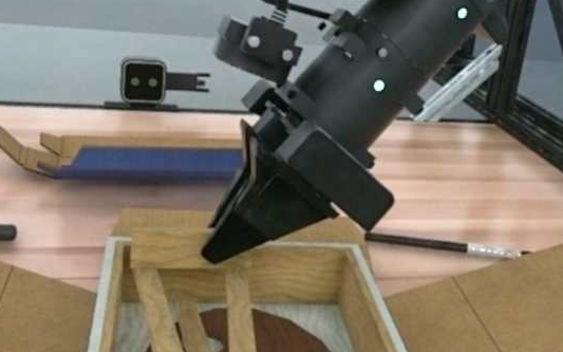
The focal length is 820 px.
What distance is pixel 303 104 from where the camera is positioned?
0.432 meters

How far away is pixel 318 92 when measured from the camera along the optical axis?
436mm

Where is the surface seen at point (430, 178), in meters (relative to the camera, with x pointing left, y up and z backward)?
(-0.143, -0.002, -0.782)

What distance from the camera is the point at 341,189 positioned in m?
0.377

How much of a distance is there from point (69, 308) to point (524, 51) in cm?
63.0

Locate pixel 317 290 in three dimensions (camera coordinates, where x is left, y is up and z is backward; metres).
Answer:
(-0.023, -0.072, -0.523)

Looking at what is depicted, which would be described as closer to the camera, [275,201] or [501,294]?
[275,201]

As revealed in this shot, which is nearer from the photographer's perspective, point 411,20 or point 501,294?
point 411,20

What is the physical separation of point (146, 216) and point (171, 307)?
0.295ft

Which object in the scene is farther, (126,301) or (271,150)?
(126,301)

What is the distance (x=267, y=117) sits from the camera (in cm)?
47.9

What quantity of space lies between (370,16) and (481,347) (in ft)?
0.665

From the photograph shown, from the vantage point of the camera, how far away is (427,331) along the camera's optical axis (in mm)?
504

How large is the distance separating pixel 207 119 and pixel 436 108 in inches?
10.79

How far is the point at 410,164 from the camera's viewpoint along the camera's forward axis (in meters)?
0.813

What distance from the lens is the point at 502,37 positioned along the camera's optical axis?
46.1 cm

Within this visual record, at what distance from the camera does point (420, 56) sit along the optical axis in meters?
0.433
